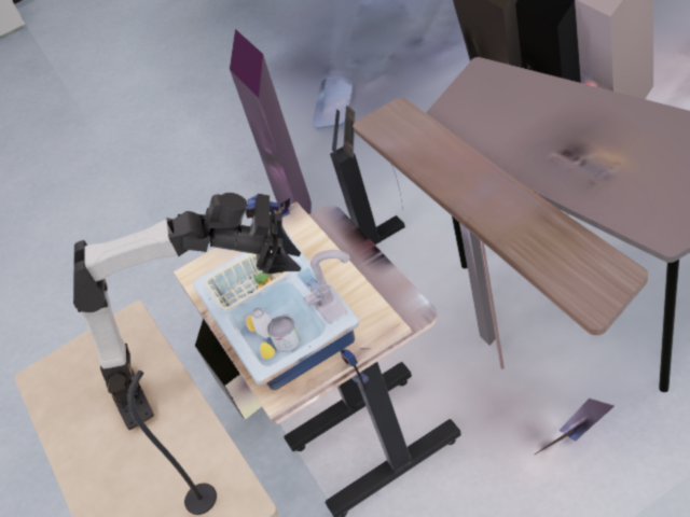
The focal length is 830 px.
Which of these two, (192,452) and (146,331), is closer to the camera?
(192,452)

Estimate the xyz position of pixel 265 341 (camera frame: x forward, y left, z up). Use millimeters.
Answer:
(1949, 187, -197)

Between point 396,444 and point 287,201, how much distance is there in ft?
2.432

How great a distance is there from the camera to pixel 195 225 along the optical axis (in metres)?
1.695

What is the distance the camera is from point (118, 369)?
190.3 cm

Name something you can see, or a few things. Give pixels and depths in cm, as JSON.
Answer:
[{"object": "yellow dish rack", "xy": [248, 296], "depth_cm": 197.5}, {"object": "light grey container", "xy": [261, 329], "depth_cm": 193.5}, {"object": "grey topped can", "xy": [283, 344], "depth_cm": 189.2}, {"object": "grey faucet spout", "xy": [321, 279], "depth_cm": 184.6}]

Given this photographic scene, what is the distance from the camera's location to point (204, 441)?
1.891 m

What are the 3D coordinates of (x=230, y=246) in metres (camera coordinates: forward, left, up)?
(1.729, 0.240, 0.026)

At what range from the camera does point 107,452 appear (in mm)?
1932

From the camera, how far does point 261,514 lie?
1.731m

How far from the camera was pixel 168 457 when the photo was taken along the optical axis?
5.409ft

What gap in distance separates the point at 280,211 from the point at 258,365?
1.852 ft

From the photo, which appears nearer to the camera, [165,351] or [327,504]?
[165,351]

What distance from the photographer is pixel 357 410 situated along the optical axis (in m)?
2.588

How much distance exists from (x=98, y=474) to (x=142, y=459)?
0.107 m

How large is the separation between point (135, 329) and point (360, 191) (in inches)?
41.08

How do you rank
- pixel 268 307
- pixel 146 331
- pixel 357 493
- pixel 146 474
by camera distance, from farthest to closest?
pixel 357 493
pixel 146 331
pixel 268 307
pixel 146 474

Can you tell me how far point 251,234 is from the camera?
173.2cm
